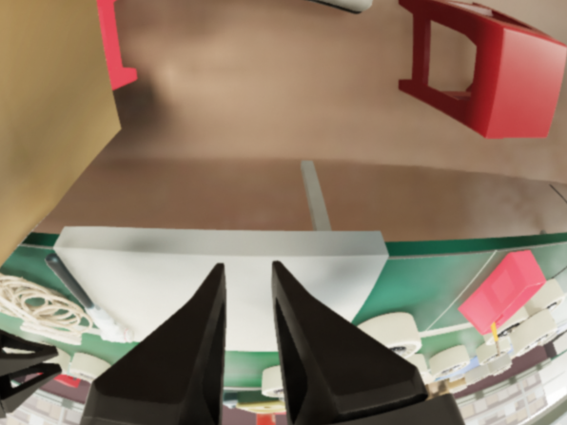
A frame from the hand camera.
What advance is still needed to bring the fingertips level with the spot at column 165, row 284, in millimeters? 218 mm
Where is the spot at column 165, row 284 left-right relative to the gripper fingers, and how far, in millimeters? 120 mm left
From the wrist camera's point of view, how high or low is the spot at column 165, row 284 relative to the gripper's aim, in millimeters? 229 mm down
